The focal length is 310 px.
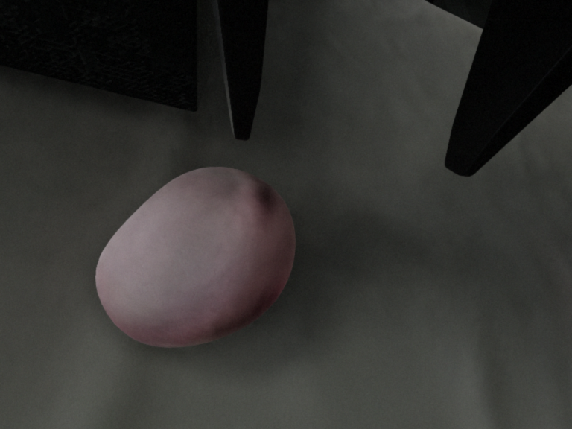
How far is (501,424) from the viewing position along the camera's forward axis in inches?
6.05

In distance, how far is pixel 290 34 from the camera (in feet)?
0.747

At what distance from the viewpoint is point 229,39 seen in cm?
6.7

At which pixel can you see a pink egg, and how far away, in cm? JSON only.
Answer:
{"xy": [221, 271], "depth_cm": 8.1}

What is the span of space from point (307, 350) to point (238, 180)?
83mm

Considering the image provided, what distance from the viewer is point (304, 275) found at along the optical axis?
0.493 feet

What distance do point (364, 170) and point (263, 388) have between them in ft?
0.445

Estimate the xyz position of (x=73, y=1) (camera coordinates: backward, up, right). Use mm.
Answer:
(-95, 66, -66)

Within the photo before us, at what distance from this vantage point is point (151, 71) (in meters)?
0.116

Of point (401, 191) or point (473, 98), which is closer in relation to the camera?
point (473, 98)

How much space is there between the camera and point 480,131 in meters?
0.104

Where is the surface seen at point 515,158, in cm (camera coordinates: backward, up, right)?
(-27.1, 4.9, 20.1)

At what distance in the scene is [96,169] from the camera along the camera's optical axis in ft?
0.444

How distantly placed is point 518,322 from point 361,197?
12.4 centimetres

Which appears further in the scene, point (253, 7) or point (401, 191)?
point (401, 191)

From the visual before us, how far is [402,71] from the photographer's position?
0.264 meters

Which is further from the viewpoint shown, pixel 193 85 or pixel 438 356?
pixel 438 356

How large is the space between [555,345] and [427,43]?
27.5 cm
